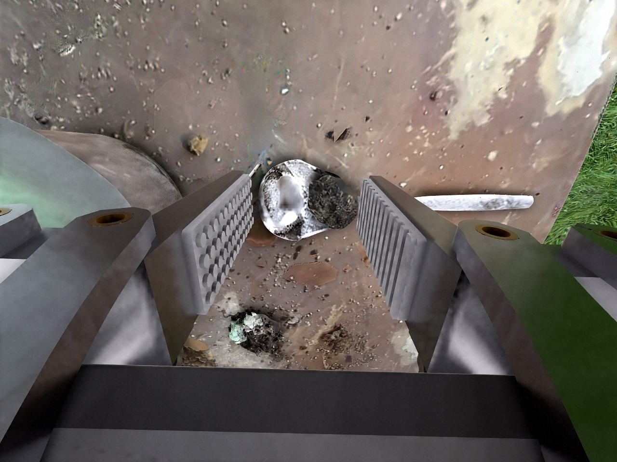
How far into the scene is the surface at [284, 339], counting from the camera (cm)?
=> 25.5 cm
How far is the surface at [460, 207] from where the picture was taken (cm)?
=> 19.7 cm
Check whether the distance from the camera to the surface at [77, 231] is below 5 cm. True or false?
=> true
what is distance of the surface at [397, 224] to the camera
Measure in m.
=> 0.059 m
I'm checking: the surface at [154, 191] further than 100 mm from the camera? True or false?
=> true
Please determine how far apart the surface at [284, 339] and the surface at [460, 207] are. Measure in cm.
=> 19.8 cm
